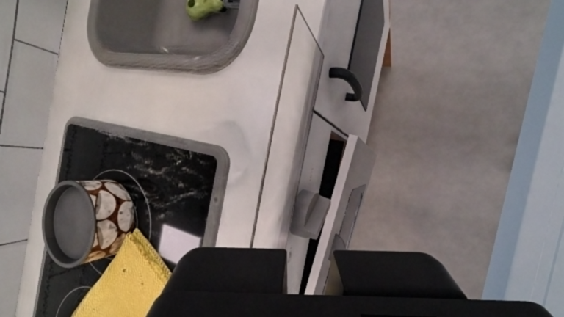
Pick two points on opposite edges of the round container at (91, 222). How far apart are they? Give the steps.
Real size ≈ 7.1 cm
Opposite edges: (41, 224), (134, 222)
Size in the image = sqrt((134 - 41)^2 + (224 - 222)^2) = 93 px
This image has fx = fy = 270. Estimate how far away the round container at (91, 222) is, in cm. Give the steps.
Distance from the camera = focal length * real size / size in the image = 270 * 7.1 / 93 = 20.6 cm
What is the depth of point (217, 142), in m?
0.193
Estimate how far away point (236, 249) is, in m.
0.050
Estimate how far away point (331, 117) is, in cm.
26.8
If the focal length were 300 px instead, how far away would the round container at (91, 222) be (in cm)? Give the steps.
Distance from the camera = focal length * real size / size in the image = 300 * 7.1 / 93 = 22.9 cm
